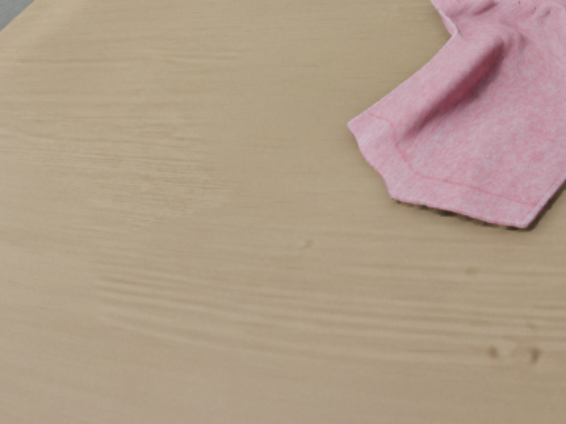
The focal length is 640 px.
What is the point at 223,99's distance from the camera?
438 millimetres

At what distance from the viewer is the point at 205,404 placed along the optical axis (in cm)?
27.0

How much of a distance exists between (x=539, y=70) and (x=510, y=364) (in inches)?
8.35

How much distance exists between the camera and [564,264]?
27.9 cm

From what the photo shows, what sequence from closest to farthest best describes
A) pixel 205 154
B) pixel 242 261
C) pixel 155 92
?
pixel 242 261 → pixel 205 154 → pixel 155 92

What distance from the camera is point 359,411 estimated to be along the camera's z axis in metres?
0.253

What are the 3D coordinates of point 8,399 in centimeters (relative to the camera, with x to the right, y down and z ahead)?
(-13.4, 9.7, 28.8)

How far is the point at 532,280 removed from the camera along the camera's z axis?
10.92 inches

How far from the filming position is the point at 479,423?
0.236m

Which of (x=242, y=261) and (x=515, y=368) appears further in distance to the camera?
(x=242, y=261)

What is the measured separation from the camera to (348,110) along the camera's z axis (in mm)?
399

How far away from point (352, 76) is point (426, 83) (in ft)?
0.221

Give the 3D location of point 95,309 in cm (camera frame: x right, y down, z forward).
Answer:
(-9.7, 5.3, 32.2)

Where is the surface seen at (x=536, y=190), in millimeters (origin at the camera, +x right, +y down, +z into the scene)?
(129, -8, 307)

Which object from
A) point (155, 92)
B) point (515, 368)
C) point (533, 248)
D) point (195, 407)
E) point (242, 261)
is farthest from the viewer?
point (155, 92)

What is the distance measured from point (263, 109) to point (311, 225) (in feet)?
0.383

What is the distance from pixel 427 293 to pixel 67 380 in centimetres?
17.5

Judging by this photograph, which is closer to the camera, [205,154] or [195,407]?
[195,407]

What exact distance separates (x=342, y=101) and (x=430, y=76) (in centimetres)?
6.1

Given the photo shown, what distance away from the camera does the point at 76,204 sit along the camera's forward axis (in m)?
0.387

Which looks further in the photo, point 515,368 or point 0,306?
point 0,306

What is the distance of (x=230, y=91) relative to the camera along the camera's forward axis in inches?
17.48

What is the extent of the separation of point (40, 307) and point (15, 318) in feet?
0.052
